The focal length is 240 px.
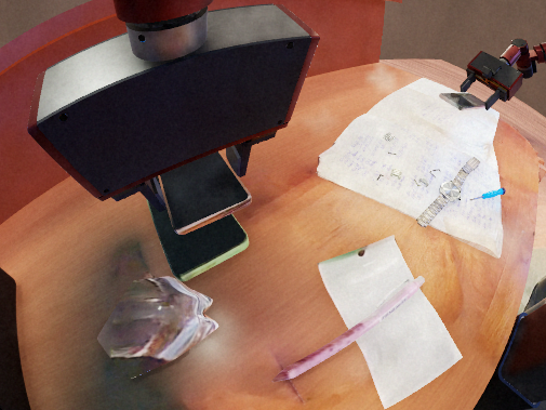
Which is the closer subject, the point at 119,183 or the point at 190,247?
the point at 119,183

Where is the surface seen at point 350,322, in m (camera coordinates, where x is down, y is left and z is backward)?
(0.093, -0.060, -0.171)

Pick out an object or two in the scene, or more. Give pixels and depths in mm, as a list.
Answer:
- white rectangular packet [396,345]: 152 mm
- silver watch [444,190]: 241 mm
- pink pen [346,341]: 154 mm
- open notebook [360,156]: 295 mm
- clear plastic bag [158,339]: 152 mm

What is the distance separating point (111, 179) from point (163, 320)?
10.6cm

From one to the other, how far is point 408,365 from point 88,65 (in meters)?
0.271

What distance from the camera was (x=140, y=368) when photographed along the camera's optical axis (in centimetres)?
14.4

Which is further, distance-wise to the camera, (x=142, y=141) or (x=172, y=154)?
(x=172, y=154)

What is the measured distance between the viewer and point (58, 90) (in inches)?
2.77

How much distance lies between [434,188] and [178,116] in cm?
28.7

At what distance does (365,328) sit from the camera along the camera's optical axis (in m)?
0.158

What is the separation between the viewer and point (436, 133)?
32.5 centimetres

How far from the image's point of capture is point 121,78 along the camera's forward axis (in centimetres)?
7.7

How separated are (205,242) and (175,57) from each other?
0.548 ft

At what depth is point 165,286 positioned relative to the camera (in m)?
0.180

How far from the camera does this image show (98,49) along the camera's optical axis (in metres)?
0.082

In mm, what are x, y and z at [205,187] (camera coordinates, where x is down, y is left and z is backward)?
(-16, 64, -226)

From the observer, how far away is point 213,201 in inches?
8.37

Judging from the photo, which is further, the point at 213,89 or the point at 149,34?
the point at 213,89
